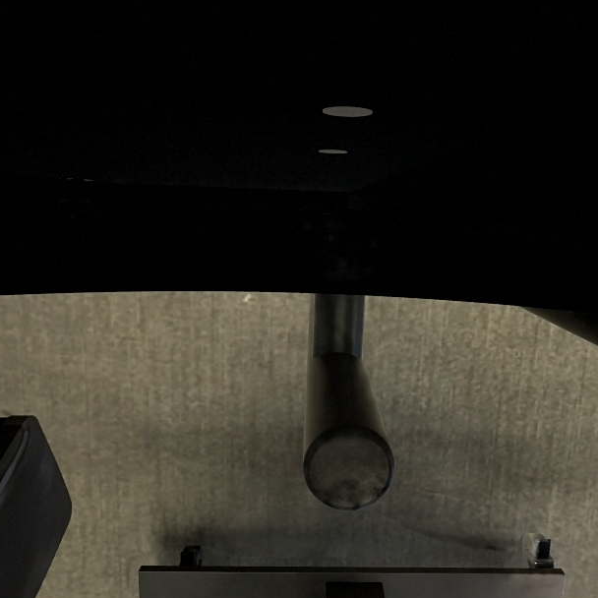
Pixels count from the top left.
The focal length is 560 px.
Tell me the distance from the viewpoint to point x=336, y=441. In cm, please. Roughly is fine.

7 cm

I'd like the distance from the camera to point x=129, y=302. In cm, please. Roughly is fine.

82 cm

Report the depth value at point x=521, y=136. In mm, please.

116 mm

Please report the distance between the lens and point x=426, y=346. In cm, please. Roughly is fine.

82 cm

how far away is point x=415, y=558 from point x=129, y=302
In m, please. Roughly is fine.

0.59 m

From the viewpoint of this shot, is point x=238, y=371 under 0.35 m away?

nope

